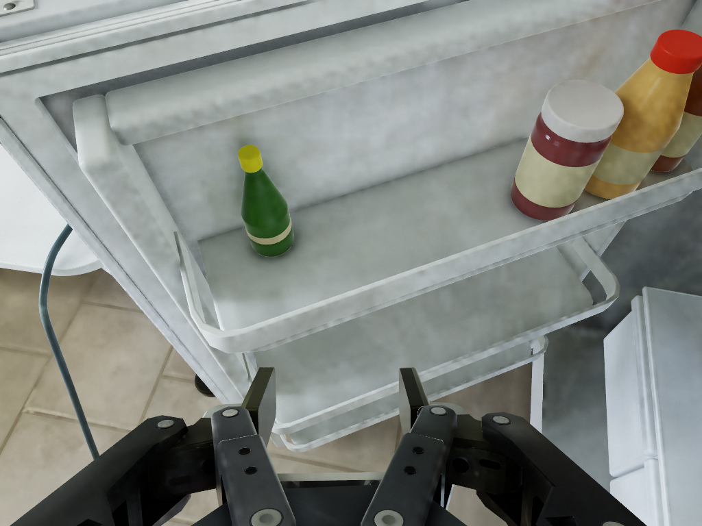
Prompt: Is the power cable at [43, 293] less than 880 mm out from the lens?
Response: yes

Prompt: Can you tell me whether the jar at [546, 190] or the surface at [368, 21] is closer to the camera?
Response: Going with the surface at [368, 21].

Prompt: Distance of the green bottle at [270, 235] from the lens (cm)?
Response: It's roughly 45.9 cm from the lens.

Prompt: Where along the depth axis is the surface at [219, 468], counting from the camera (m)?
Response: Depth: 0.132 m.

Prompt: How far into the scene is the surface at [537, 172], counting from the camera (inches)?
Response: Around 18.2 in.

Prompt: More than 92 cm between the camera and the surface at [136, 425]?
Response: yes

